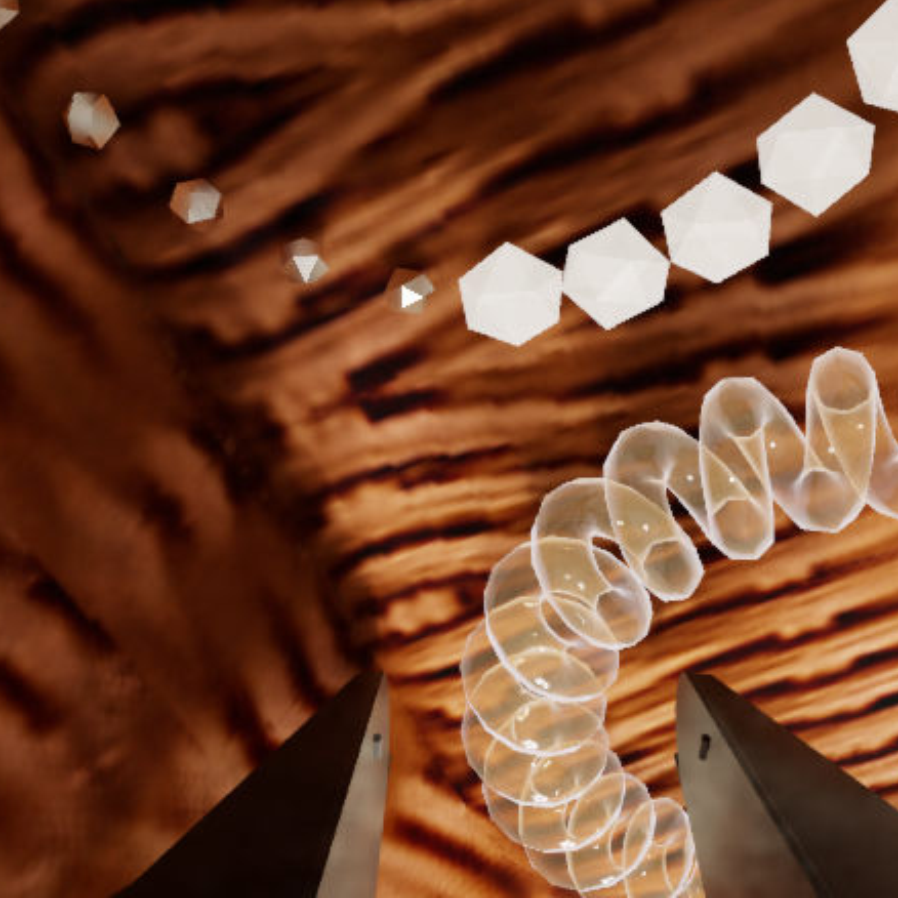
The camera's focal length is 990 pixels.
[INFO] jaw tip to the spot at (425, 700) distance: 0.011 m
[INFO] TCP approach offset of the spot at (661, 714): 0.009 m
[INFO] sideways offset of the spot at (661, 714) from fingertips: 0.010 m to the right
